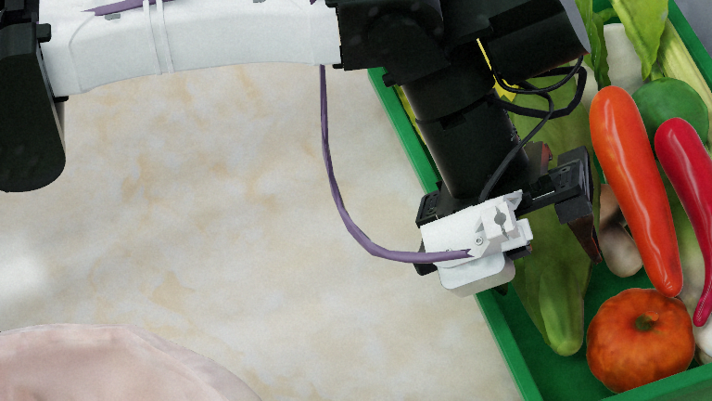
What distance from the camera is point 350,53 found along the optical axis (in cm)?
111.7

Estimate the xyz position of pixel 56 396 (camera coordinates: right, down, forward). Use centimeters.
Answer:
(-17.2, 11.2, 104.5)

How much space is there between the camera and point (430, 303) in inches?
53.36

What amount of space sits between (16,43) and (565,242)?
0.427 metres

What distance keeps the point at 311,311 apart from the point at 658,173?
275 millimetres

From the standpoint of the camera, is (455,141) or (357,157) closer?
(455,141)

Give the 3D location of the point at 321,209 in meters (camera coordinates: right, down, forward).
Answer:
(-0.027, 0.007, 1.420)

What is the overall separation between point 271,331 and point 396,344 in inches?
3.70

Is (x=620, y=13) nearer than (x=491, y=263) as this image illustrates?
No

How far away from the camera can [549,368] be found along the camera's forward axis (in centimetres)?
130.8

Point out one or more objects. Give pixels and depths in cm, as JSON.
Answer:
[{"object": "orange vegetable", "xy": [648, 212], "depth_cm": 127.8}]

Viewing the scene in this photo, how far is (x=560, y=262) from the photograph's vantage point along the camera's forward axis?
1286 millimetres

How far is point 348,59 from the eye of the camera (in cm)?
112.1

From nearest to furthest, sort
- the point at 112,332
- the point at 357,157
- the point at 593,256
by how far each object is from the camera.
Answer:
the point at 112,332, the point at 593,256, the point at 357,157

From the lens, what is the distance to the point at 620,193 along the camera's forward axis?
1298 millimetres

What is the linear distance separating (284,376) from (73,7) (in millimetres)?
352

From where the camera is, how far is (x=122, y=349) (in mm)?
1017

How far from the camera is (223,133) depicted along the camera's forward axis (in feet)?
4.846
